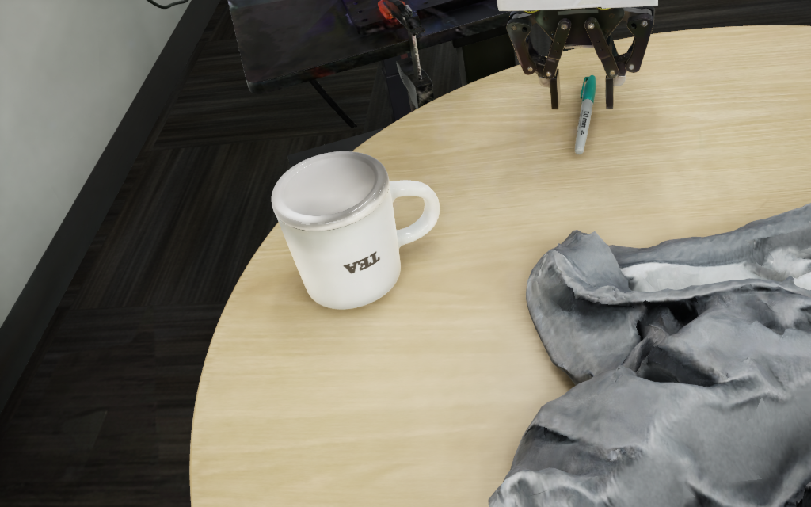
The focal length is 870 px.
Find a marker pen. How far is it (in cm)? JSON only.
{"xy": [578, 146], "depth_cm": 85.7}
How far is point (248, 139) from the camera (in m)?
2.39
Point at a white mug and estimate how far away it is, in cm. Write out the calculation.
Position in the image: (317, 192)
Edge pixels: (278, 180), (400, 263)
Span in the image = √((400 − 278)² + (263 − 180)²) = 148 px
Physical span ≈ 12.7 cm
Depth = focal length × physical span ÷ span in the image = 870 × 12.7 ÷ 148 = 74.7 cm
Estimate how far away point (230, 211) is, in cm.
216.3
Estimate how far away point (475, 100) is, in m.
0.97
